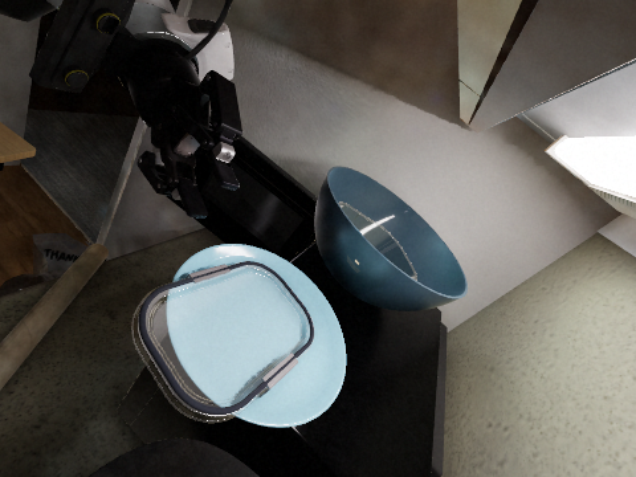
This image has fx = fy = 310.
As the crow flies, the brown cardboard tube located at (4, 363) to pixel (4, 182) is 169 cm.
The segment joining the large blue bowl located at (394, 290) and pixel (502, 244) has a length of 36 cm.
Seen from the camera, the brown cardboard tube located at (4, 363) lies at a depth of 38 cm.
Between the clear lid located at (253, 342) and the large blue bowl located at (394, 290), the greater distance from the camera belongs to the large blue bowl.
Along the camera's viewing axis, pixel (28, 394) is 41 cm out.
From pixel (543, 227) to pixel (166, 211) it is 103 cm.
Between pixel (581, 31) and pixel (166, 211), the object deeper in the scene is pixel (166, 211).
